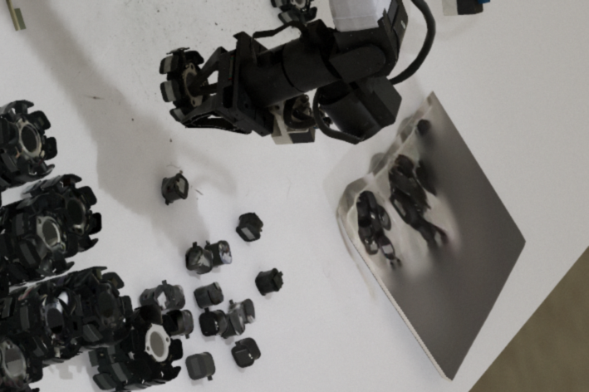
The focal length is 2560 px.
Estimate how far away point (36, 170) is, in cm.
265.4
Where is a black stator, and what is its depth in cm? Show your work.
Pixel: (29, 222)
Edges: (38, 195), (51, 276)
Apparent size = √((51 − 38)² + (276 − 195)²) = 82 px
True size ≈ 8.8 cm
Distance from the camera = focal length × true size / apparent size = 2560 × 8.8 / 82 = 274.7 cm
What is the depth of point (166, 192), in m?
2.943
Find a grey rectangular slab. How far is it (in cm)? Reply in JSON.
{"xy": [460, 253], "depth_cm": 348.2}
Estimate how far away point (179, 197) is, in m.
2.943
